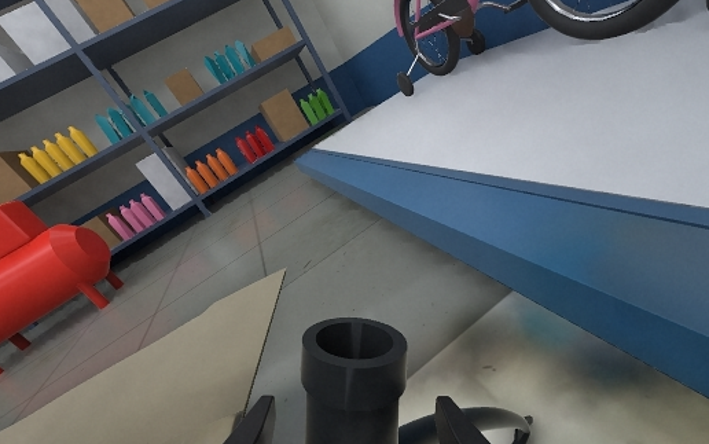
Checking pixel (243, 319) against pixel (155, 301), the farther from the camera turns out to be pixel (155, 301).
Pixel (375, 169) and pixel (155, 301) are 38.6 inches apart.
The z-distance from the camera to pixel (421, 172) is 22.6 inches.
